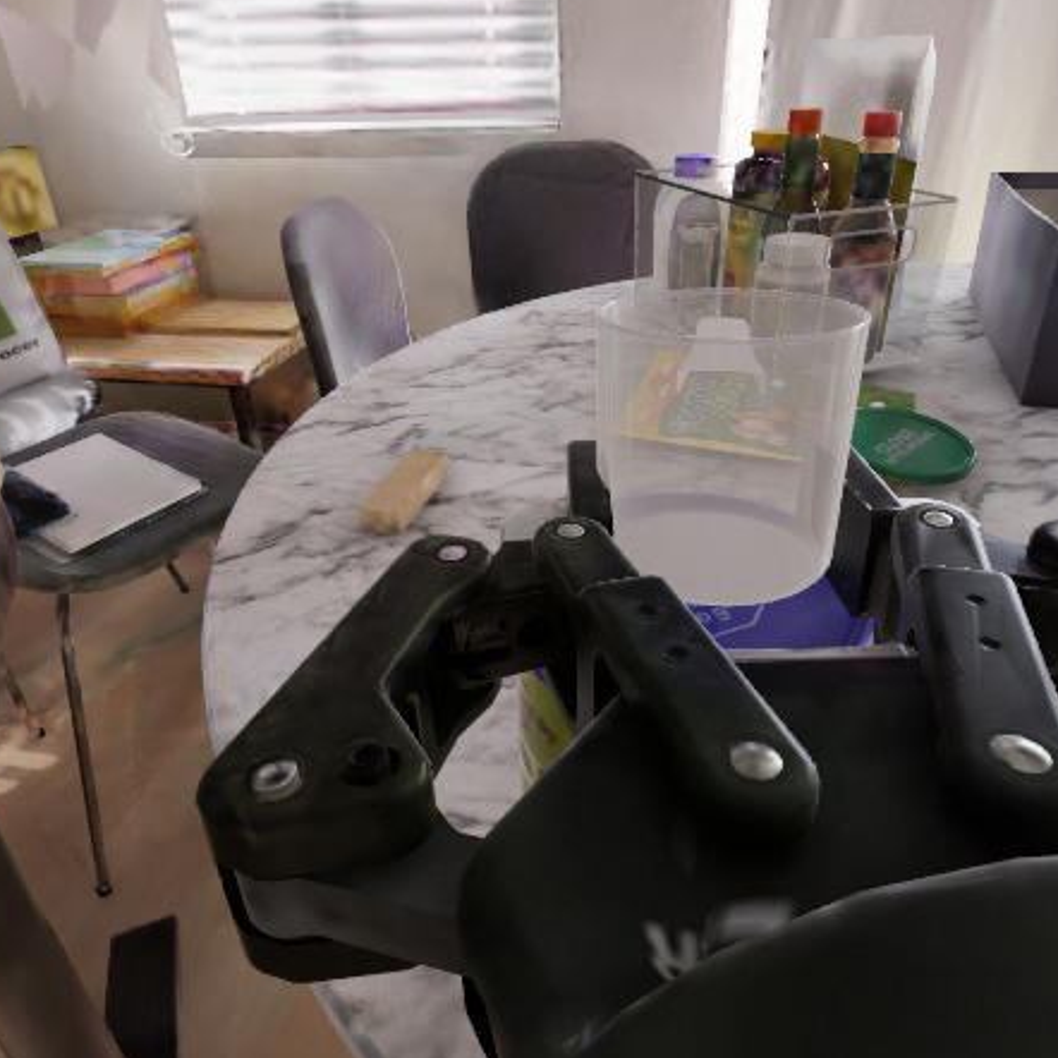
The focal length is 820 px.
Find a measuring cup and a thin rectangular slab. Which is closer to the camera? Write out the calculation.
Measuring cup: pixel (743, 377), depth ≈ 12.3 cm
Thin rectangular slab: pixel (123, 487), depth ≈ 112.1 cm
Comparison: 12.3 < 112.1
Closer: measuring cup
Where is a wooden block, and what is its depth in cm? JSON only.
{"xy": [386, 511], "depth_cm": 45.0}
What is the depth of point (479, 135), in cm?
175.3
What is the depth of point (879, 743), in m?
0.09
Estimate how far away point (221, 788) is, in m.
0.08
